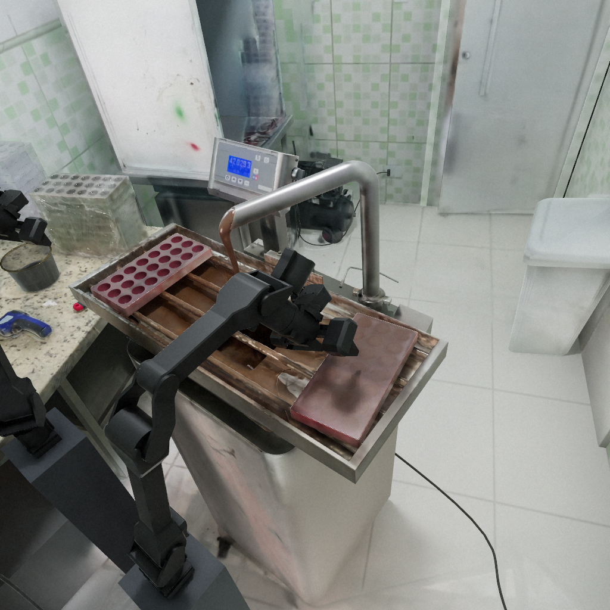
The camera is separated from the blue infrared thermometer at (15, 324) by 1.3 meters.
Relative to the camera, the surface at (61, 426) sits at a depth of 1.1 meters.
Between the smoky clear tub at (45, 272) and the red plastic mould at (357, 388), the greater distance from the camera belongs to the smoky clear tub.
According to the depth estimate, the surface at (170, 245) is 1.2 meters from the camera.
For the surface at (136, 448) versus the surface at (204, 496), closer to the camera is the surface at (136, 448).
